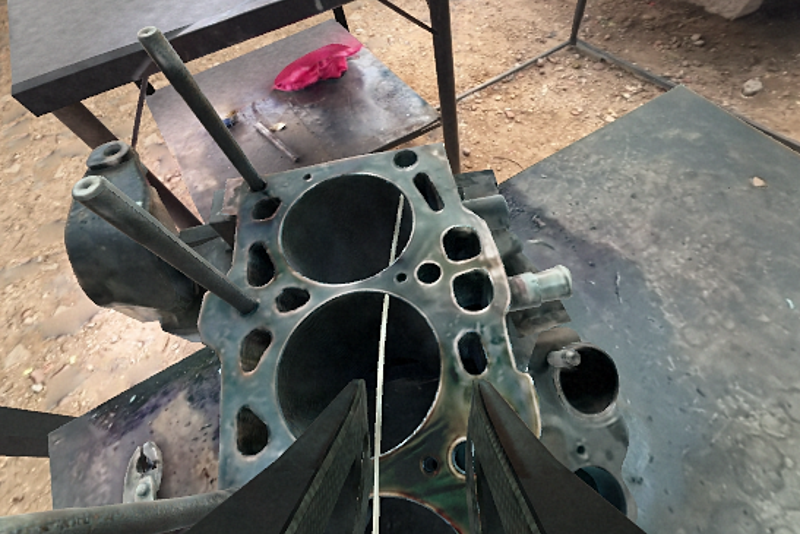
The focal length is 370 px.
hand-cam up/down offset from the gripper axis to the slip joint pliers at [148, 483]	down by 10.7 inches
Vertical gripper aim correction toward pixel [730, 463] (wrist cam)	down
fingertip-to-pixel [335, 332] lateral offset	left by 1.9 inches
the slip joint pliers at [148, 483] left-right offset from the fingertips	left by 10.4 inches
the slip joint pliers at [148, 483] distance from lens	13.9 inches
pixel [552, 385] distance (gripper tips)	5.3 inches
